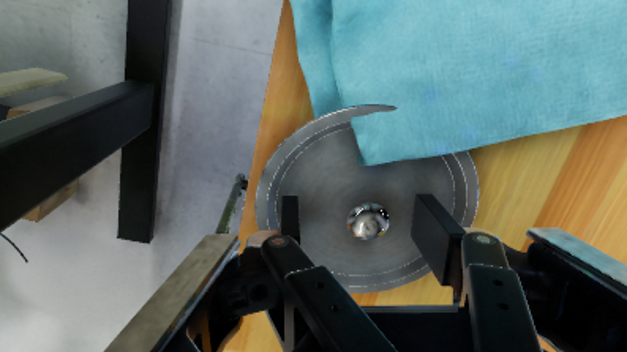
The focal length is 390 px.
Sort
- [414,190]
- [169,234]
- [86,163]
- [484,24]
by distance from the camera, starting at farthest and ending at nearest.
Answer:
[169,234] > [86,163] > [414,190] > [484,24]

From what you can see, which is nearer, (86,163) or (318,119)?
(318,119)

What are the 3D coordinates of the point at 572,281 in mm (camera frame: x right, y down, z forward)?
(72, 30, 115)

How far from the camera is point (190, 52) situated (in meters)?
0.69

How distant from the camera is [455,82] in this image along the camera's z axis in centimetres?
15.1

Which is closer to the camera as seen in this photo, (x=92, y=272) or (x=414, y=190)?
(x=414, y=190)

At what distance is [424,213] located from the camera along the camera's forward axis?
16.0 centimetres

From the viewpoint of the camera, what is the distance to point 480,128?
152mm

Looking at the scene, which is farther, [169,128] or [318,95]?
[169,128]

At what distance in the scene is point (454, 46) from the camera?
0.488ft

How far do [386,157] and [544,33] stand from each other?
7.4 cm

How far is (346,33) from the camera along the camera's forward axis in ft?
0.48

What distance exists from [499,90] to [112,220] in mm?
837

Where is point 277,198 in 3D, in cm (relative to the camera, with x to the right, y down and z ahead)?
(-1.7, 1.0, 17.5)

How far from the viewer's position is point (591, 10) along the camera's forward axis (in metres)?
0.15

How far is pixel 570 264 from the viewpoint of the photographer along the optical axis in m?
0.12

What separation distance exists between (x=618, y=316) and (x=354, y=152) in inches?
3.77

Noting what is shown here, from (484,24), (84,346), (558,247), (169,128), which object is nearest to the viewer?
(558,247)

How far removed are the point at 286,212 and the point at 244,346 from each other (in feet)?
0.35

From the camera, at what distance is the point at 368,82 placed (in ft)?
0.50

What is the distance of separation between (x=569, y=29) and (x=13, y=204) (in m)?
0.43

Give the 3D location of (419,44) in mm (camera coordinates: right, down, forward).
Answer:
(40, -50, 150)

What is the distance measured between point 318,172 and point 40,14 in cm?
75.2
